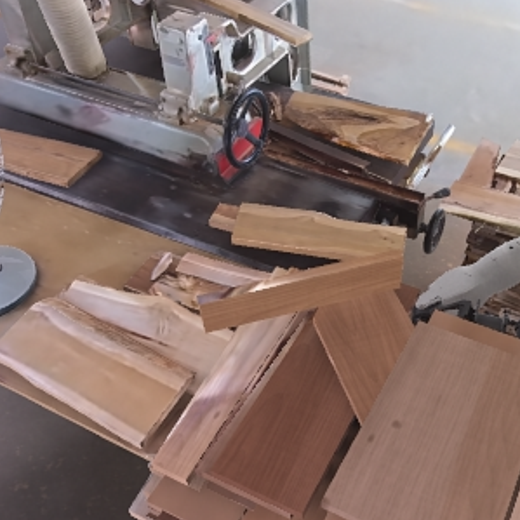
the tan plank at (72, 352), width 0.21 m
Tell me the distance from the viewpoint to the tan plank at (72, 352). 1.47 m
